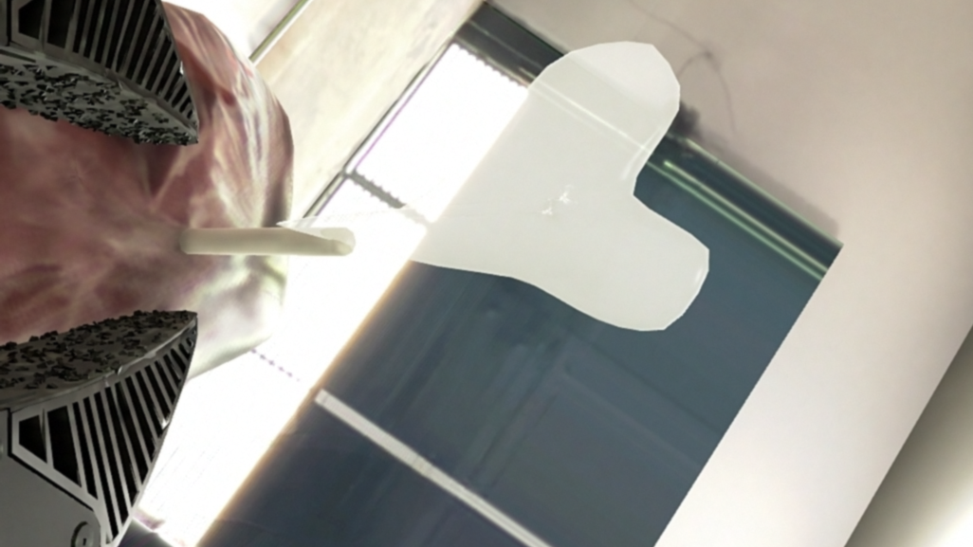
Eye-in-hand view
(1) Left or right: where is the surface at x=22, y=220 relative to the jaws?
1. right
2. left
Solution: 2.
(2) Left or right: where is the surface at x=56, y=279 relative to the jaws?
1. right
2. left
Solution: 2.
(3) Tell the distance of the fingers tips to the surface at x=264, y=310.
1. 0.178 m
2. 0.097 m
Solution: 2.
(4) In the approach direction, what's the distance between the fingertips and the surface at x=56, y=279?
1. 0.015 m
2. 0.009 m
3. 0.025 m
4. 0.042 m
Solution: 3.
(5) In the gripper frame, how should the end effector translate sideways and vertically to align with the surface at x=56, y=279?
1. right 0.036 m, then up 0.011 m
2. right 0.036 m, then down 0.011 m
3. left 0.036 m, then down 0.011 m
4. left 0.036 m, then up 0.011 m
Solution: 3.
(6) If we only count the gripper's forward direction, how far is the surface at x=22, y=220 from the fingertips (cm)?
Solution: 1.7 cm
